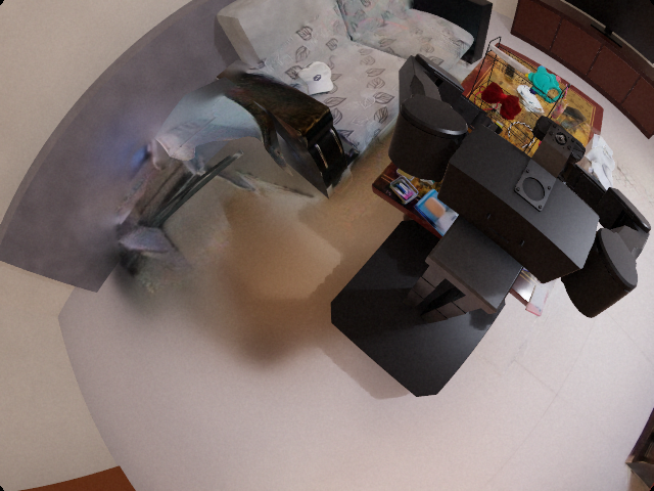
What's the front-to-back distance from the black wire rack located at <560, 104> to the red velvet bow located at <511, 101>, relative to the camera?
Measured from the camera, the red velvet bow located at <511, 101> sits behind the black wire rack located at <560, 104> by 19.0 cm.
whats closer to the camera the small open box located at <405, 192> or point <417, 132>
Comparing the small open box located at <405, 192> and point <417, 132>, the smaller distance from the camera belongs to point <417, 132>.
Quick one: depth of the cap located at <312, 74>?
Measured from the camera, the cap located at <312, 74> is 135.2 cm away.
